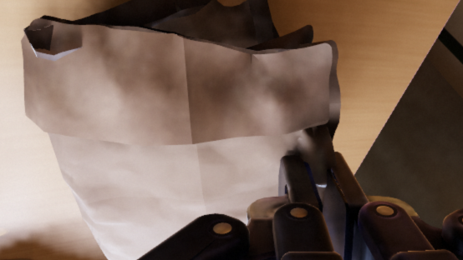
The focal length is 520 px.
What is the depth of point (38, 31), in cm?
13.4
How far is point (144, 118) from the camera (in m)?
0.14
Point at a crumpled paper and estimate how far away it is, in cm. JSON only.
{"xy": [126, 116], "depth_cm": 13.7}
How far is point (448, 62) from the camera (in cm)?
114.2
